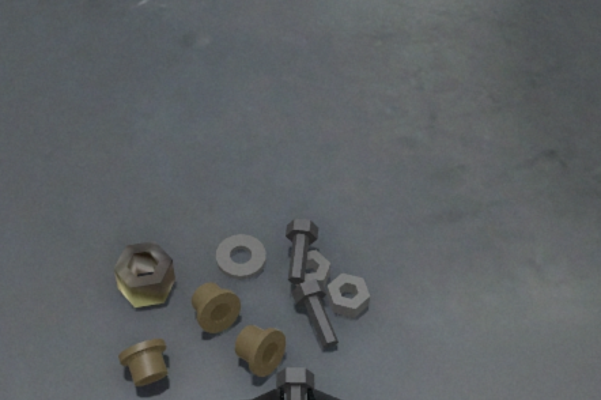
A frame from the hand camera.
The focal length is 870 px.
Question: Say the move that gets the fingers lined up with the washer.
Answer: Left 12 millimeters; up 34 millimeters.

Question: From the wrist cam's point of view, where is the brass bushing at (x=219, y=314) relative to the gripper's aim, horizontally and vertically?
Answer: Left 22 millimeters; up 16 millimeters.

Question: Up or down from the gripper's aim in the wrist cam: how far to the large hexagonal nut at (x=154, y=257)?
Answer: Up 32 millimeters.

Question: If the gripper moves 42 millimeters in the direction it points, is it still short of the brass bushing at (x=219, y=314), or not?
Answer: No.

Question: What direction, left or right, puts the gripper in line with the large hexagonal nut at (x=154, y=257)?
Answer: Left.

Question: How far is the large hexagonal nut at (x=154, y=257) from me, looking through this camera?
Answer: 266 millimeters.

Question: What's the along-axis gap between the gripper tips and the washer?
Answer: 45 millimeters.

